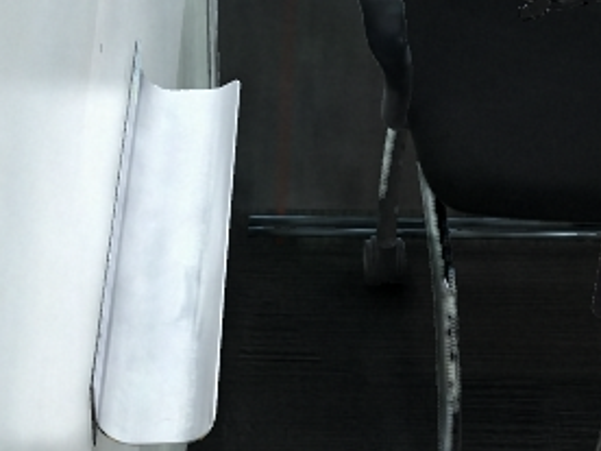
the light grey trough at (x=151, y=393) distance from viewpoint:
1.34 metres
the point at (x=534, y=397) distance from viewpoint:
2.92 metres
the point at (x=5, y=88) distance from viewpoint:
0.97 metres
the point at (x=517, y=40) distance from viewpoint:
2.71 metres
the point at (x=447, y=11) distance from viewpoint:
2.74 metres
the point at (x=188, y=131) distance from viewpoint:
1.52 metres
